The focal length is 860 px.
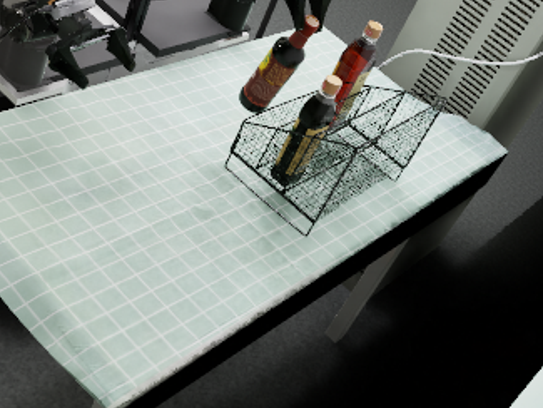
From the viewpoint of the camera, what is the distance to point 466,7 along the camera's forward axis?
2.191 m

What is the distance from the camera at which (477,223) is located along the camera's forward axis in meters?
3.300

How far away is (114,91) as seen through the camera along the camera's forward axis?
69.91 inches

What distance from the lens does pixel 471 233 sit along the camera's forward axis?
3.238 metres

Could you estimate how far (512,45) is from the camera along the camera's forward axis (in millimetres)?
2162

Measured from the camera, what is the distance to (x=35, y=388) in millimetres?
2082

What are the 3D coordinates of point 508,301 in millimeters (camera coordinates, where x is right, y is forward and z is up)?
(838, 3015, -345)

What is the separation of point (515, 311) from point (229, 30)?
5.090ft

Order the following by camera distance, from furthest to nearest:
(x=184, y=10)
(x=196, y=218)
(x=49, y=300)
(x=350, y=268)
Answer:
(x=184, y=10), (x=350, y=268), (x=196, y=218), (x=49, y=300)

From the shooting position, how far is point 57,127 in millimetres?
1628

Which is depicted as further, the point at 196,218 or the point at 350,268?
the point at 350,268

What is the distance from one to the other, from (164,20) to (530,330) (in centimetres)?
172.2

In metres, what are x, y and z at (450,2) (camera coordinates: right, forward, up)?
(0.462, 2.215, 0.520)

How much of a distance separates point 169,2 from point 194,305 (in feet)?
2.934

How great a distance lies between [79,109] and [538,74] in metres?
1.331

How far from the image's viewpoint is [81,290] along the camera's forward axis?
1367mm

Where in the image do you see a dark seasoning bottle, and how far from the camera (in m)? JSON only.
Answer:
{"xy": [319, 109], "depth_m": 1.573}

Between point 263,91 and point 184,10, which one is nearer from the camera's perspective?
point 263,91

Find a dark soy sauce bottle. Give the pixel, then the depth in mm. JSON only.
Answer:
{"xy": [269, 86], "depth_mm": 1628}
